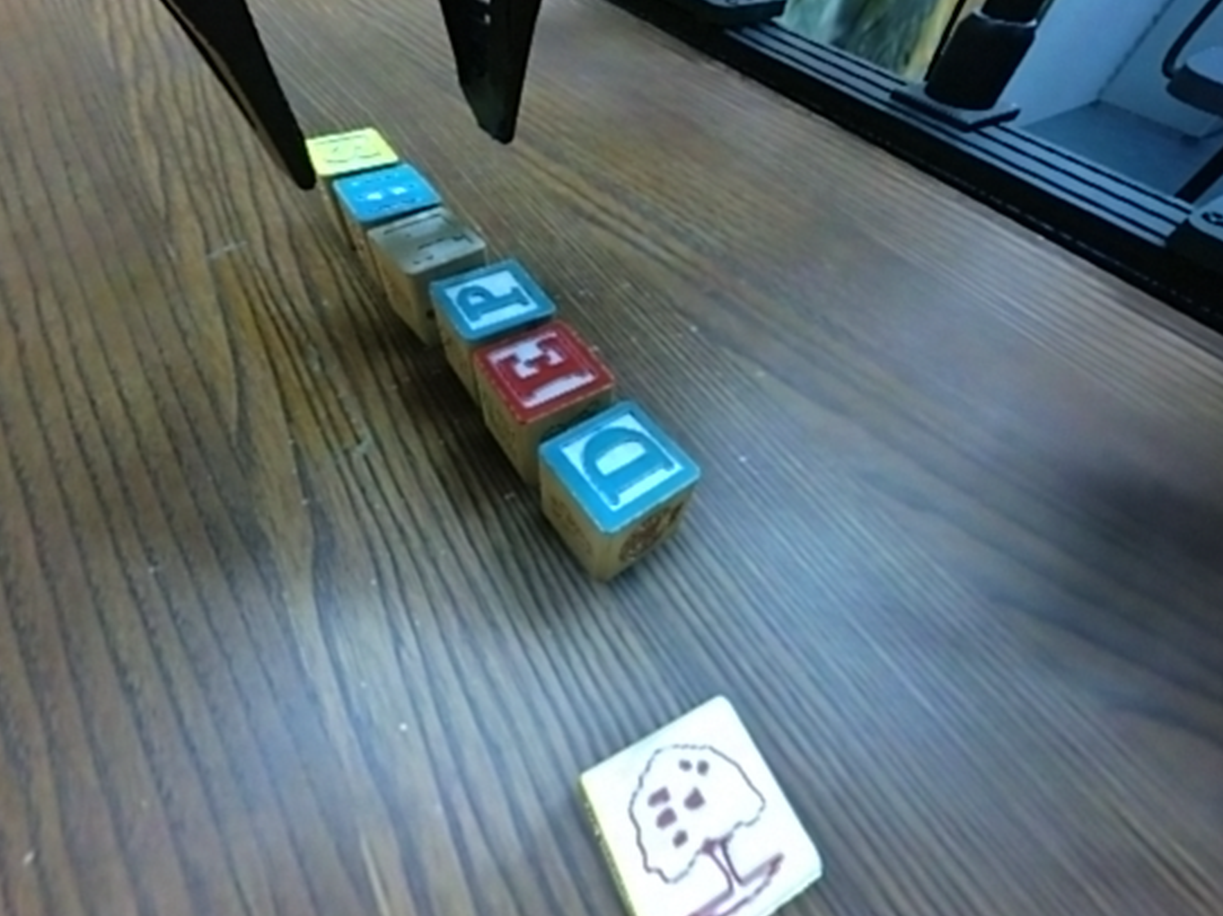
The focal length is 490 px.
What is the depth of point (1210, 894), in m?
0.105
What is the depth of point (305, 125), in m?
0.267
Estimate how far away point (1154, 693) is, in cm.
12.7
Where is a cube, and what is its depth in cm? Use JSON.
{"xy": [646, 488], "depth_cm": 11.6}
